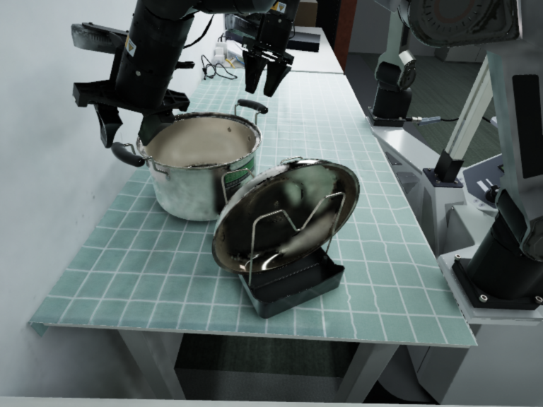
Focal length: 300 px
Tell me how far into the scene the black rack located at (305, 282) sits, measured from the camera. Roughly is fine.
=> Roughly 18 inches.
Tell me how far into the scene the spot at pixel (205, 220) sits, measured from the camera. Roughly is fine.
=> Roughly 22 inches.
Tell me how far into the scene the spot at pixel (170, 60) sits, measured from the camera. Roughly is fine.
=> Roughly 13 inches.
